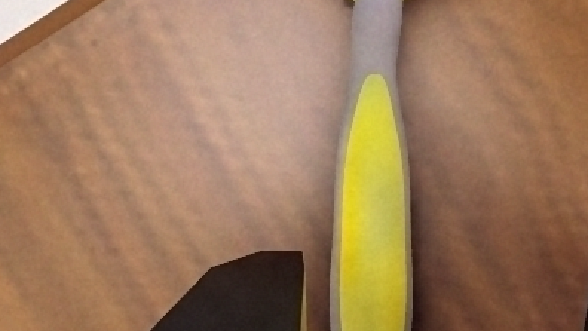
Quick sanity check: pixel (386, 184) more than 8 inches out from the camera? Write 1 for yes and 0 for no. 0
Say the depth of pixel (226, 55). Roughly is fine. 5 inches
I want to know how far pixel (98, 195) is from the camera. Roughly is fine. 5 inches
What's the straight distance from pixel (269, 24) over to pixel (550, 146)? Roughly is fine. 3 inches
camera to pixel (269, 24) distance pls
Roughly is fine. 5 inches
